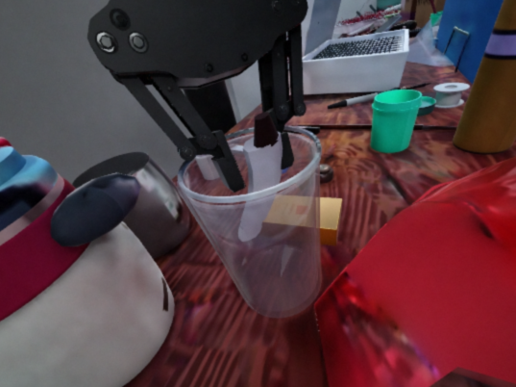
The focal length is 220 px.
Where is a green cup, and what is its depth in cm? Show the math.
Position in the image: (390, 111)
Edges: (394, 152), (397, 89)
Span in pixels = sqrt((397 - 394)^2 + (152 - 89)^2) = 63 px
Actual span: about 9.3 cm
Depth = focal length * actual span / span in pixels = 220 * 9.3 / 63 = 32.5 cm
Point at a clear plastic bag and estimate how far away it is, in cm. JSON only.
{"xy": [418, 54], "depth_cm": 68.7}
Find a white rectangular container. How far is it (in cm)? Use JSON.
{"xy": [376, 65], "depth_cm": 50.3}
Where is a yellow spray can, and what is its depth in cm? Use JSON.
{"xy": [508, 90], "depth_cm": 25.1}
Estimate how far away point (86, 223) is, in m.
0.118
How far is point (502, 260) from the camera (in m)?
0.145
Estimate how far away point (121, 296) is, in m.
0.144
